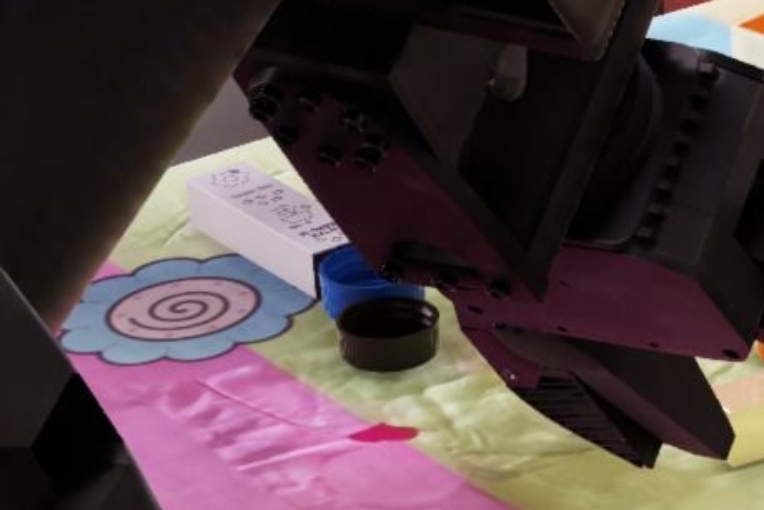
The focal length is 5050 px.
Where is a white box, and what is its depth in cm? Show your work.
Position in the image: (245, 224)
Endpoints: (244, 256), (286, 185)
Size in the image = sqrt((286 - 244)^2 + (256 - 185)^2) = 82 px
True size: about 2.7 cm
Distance = focal length * true size / size in the image = 5050 * 2.7 / 82 = 166.3 cm
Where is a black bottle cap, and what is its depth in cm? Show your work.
Position in the image: (372, 320)
Endpoints: (338, 335), (439, 335)
Size in the image = 439 - 338 = 101 px
True size: about 3.0 cm
Distance = focal length * true size / size in the image = 5050 * 3.0 / 101 = 150.0 cm
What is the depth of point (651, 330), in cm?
112.6
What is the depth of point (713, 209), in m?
1.10
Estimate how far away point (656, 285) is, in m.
1.10
